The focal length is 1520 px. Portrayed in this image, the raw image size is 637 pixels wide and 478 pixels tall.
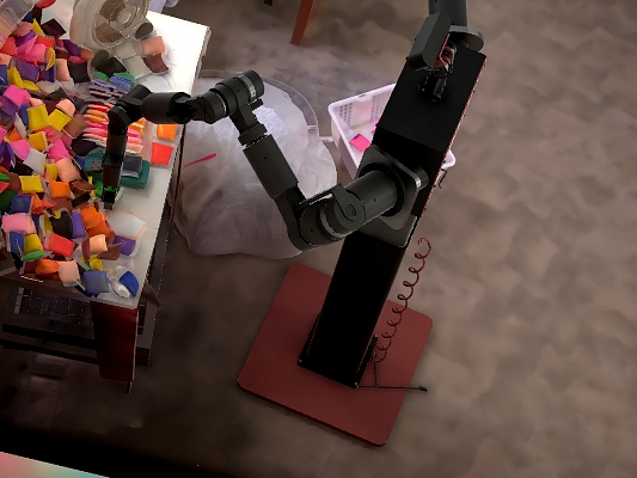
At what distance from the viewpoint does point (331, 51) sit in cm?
516.5

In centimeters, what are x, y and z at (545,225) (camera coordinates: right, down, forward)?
(73.4, -4.4, 492.4)

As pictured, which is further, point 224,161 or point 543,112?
point 543,112

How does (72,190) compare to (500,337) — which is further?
(500,337)

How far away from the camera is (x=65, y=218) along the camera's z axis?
11.991 feet

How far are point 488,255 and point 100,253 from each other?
1.568 metres

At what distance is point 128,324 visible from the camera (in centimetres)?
372.2

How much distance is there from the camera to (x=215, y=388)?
4425 mm

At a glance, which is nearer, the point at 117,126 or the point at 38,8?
the point at 117,126

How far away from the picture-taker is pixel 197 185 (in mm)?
4483

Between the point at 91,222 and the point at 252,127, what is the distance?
626mm

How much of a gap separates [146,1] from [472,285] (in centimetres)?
142.6

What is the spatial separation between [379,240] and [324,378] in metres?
0.740

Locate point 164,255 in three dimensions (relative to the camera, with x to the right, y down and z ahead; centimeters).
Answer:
(-45.7, 4.8, 451.6)

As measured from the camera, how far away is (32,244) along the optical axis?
3578mm

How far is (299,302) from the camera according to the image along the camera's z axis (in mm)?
4590

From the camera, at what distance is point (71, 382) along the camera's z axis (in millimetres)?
4362
